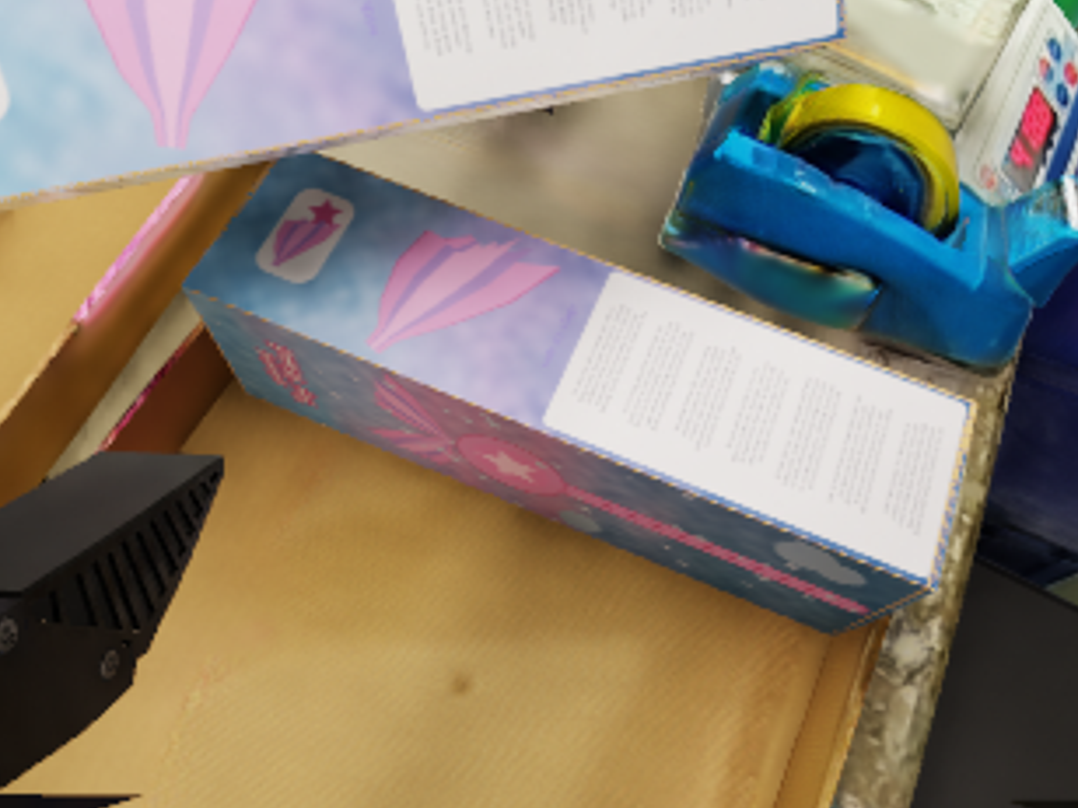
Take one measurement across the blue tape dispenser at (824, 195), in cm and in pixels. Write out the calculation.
Physical size ≈ 19.0 cm
Edge pixels: (700, 139), (1049, 297)
Size in pixels = √((1049 − 700)² + (297 − 139)²) = 383 px
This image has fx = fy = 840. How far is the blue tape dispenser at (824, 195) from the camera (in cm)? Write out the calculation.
Distance = focal length × physical size ÷ size in pixels = 840 × 19.0 ÷ 383 = 41.7 cm
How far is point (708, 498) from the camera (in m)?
0.32
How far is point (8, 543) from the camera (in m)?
0.13
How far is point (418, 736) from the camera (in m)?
0.37
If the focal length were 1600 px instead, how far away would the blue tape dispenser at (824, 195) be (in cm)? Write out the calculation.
Distance = focal length × physical size ÷ size in pixels = 1600 × 19.0 ÷ 383 = 79.4 cm
